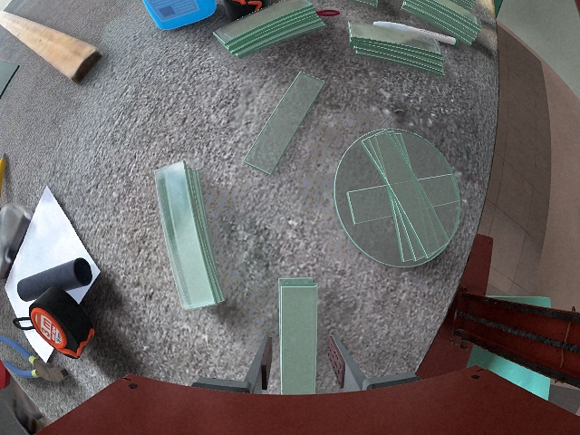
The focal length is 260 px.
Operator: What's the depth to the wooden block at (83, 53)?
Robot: Somewhere near 242mm.
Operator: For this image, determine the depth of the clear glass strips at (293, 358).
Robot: It's about 191mm away.
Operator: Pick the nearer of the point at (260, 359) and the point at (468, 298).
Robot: It's the point at (260, 359).
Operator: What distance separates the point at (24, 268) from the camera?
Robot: I'd say 218mm.
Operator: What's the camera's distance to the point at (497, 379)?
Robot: Estimated at 66mm.
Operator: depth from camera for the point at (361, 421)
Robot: The depth is 62mm.
